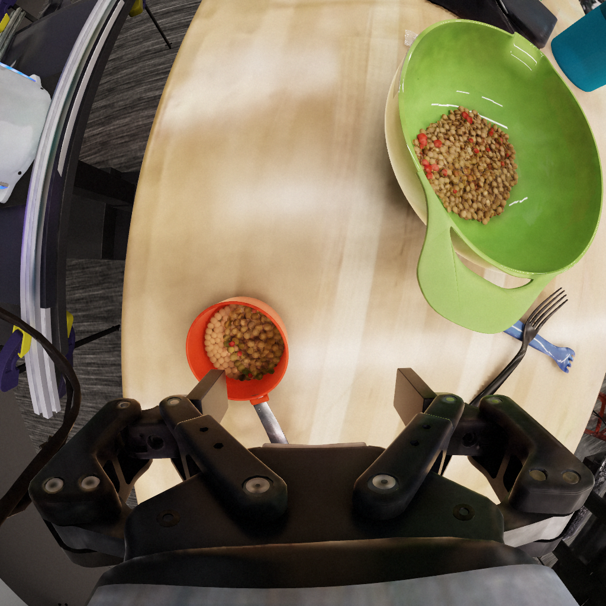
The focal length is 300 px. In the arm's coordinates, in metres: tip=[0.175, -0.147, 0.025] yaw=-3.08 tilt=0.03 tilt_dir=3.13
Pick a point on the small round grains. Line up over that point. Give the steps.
Small round grains: pixel (228, 335)
Going straight down, the gripper lands at: (304, 339)
Offset right in the picture ≈ -0.058 m
Offset up in the picture ≈ 0.007 m
Picture right, in the arm's axes = (cos(yaw), sin(yaw)) = (cos(-3.08), sin(-3.08)) = (-0.998, -0.062)
Picture up, in the arm's axes = (-sin(yaw), cos(yaw)) = (0.062, -0.998)
Move = offset right × picture right + offset up × picture up = -0.058 × (-0.998, -0.062) + 0.007 × (0.062, -0.998) = (0.058, -0.003) m
New position = tip + move = (0.175, -0.147) + (0.058, -0.003) = (0.233, -0.150) m
Length of the move = √(0.058² + (-0.003)²) = 0.058 m
Already lined up (within 0.02 m)? 0.058 ≥ 0.02, so no
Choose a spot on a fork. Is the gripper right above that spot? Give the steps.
Fork: pixel (528, 331)
Going straight down, the gripper lands at: (304, 339)
Offset right in the picture ≈ 0.221 m
Offset up in the picture ≈ 0.000 m
Picture right, in the arm's axes = (cos(yaw), sin(yaw)) = (cos(-3.08), sin(-3.08)) = (-0.998, -0.062)
Picture up, in the arm's axes = (-sin(yaw), cos(yaw)) = (0.062, -0.998)
Move = offset right × picture right + offset up × picture up = 0.221 × (-0.998, -0.062) + 0.000 × (0.062, -0.998) = (-0.221, -0.014) m
New position = tip + move = (0.175, -0.147) + (-0.221, -0.014) = (-0.046, -0.161) m
Length of the move = √((-0.221)² + (-0.014)²) = 0.221 m
Lined up (within 0.02 m)? 0.221 ≥ 0.02, so no
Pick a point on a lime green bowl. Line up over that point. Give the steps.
Lime green bowl: pixel (508, 65)
Going straight down, the gripper lands at: (304, 339)
Offset right in the picture ≈ 0.169 m
Offset up in the picture ≈ 0.235 m
Picture right, in the arm's axes = (cos(yaw), sin(yaw)) = (cos(-3.08), sin(-3.08)) = (-0.998, -0.062)
Picture up, in the arm's axes = (-sin(yaw), cos(yaw)) = (0.062, -0.998)
Move = offset right × picture right + offset up × picture up = 0.169 × (-0.998, -0.062) + 0.235 × (0.062, -0.998) = (-0.154, -0.245) m
New position = tip + move = (0.175, -0.147) + (-0.154, -0.245) = (0.021, -0.392) m
Length of the move = √((-0.154)² + (-0.245)²) = 0.289 m
Already lined up (within 0.02 m)? 0.289 ≥ 0.02, so no
